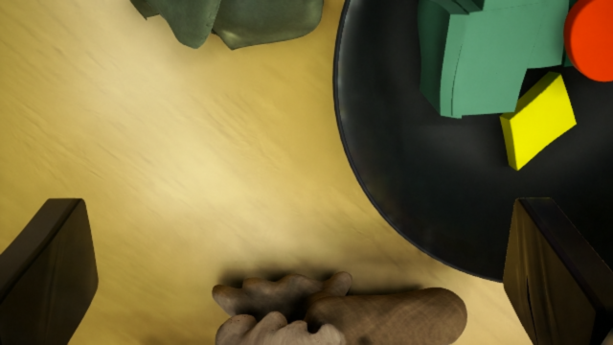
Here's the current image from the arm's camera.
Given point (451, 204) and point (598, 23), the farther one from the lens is point (451, 204).
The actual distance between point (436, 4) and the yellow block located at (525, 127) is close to 6.7 cm.
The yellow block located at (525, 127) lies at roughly 26.0 cm from the camera.
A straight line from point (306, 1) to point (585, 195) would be 14.7 cm long.
